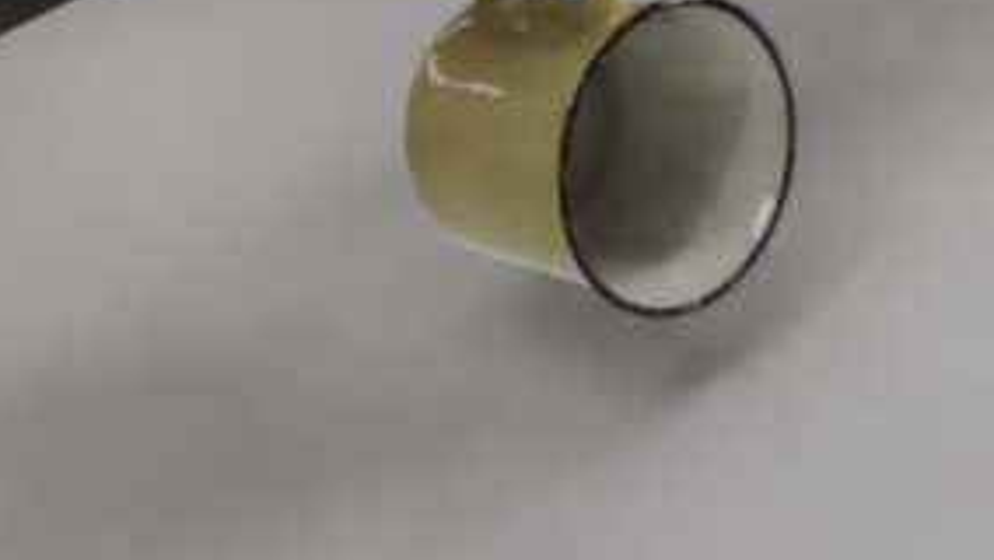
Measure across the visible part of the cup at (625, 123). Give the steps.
True size ≈ 11.9 cm
Endpoints: (434, 39), (787, 195)
Apparent size = √((787 - 434)² + (195 - 39)²) = 386 px
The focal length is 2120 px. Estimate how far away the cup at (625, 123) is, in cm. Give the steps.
Depth = focal length × true size / apparent size = 2120 × 11.9 / 386 = 65.4 cm
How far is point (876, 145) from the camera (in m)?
0.769
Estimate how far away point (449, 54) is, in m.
0.651
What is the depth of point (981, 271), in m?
0.678
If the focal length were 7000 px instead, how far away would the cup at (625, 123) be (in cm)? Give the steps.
Depth = focal length × true size / apparent size = 7000 × 11.9 / 386 = 215.8 cm
